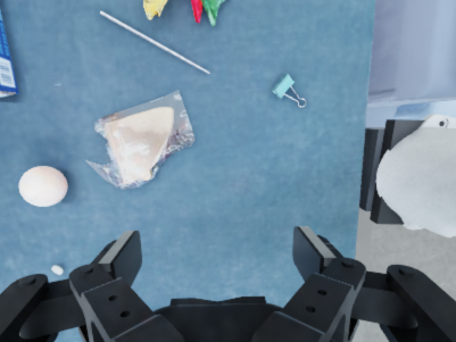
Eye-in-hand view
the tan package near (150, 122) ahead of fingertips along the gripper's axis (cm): 27
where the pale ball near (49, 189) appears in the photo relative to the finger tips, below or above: above
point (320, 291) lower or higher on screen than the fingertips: lower
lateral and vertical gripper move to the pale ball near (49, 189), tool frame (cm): 25 left and 3 down
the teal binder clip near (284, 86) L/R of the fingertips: right
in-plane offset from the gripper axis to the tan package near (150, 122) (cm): 10 left and 7 up
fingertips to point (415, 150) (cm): 29 right, 3 up and 23 forward
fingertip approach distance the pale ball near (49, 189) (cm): 24
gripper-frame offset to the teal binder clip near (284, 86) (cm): 11 right, 12 up and 28 forward
